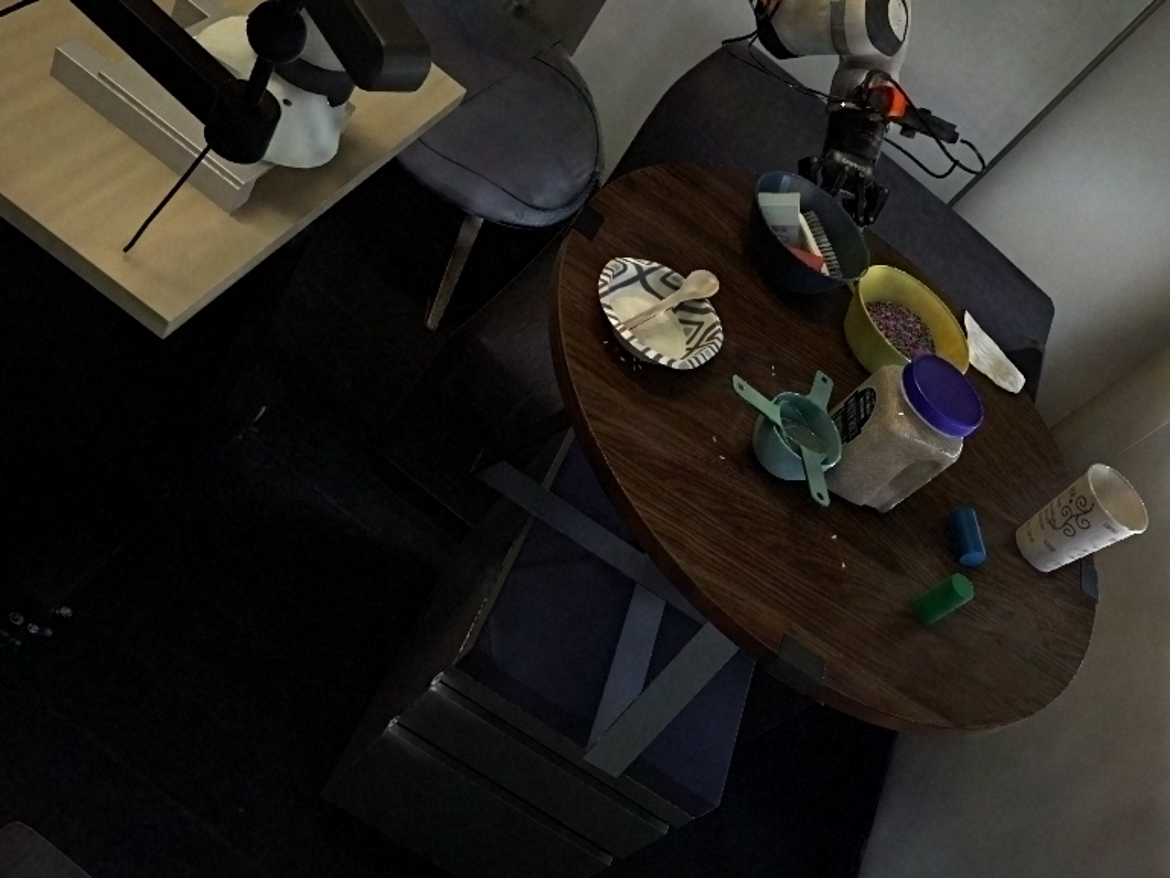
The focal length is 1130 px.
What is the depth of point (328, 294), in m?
2.504
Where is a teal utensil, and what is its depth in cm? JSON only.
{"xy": [811, 453], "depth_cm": 114.1}
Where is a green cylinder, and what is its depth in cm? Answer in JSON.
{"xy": [957, 590], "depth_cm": 113.4}
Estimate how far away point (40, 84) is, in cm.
131.2
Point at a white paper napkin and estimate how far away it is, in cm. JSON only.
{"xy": [994, 369], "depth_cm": 154.4}
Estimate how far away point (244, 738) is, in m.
1.856
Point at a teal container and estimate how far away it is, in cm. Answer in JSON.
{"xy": [826, 432], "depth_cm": 119.9}
